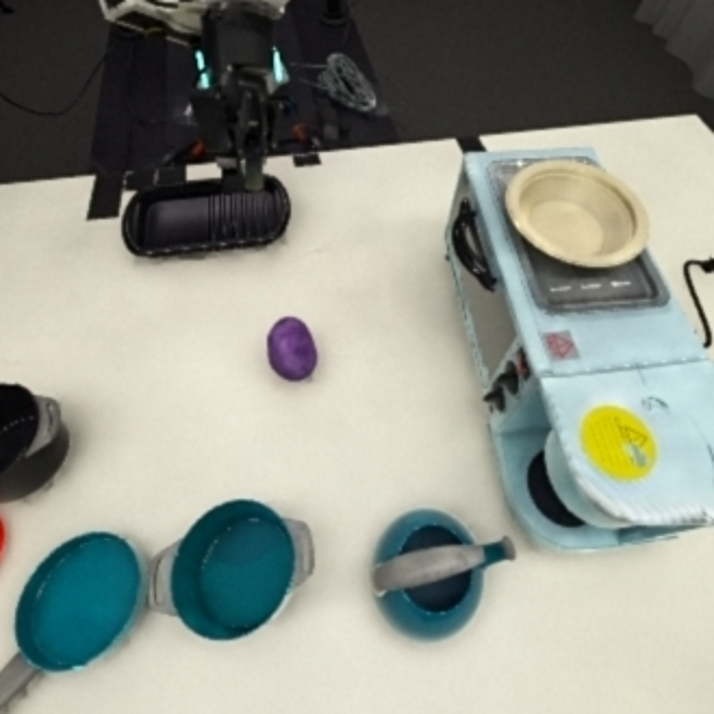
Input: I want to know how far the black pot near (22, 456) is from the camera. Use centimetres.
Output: The black pot near (22, 456) has a depth from the camera of 54.3 cm.
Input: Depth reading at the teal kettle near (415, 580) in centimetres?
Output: Looking through the camera, the teal kettle near (415, 580) is about 45.2 cm away.
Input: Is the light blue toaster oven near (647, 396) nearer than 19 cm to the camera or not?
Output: no
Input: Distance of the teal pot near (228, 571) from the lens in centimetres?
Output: The camera is separated from the teal pot near (228, 571) by 57.4 cm.
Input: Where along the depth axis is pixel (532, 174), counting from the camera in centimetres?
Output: Pixel (532, 174) has a depth from the camera of 50.9 cm.
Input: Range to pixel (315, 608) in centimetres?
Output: From where the picture was taken, pixel (315, 608) is about 56.1 cm away.
